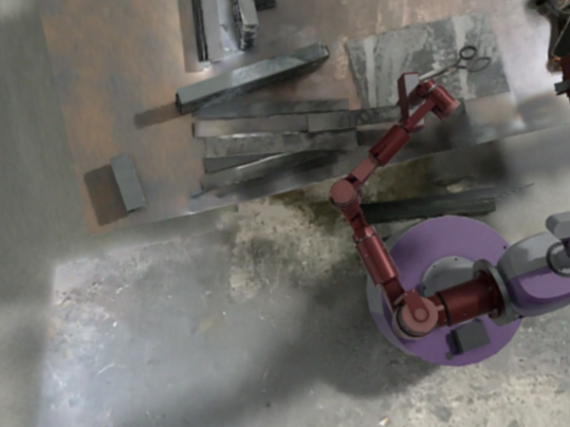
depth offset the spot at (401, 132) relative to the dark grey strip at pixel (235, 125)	-0.42 meters.
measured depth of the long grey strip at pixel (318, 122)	2.21 meters.
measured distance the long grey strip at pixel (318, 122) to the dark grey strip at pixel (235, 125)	0.28 meters.
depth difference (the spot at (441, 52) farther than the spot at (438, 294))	0.55 meters.
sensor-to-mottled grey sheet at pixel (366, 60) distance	2.35 meters.
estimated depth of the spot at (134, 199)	2.17 meters.
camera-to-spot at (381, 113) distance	2.21 meters.
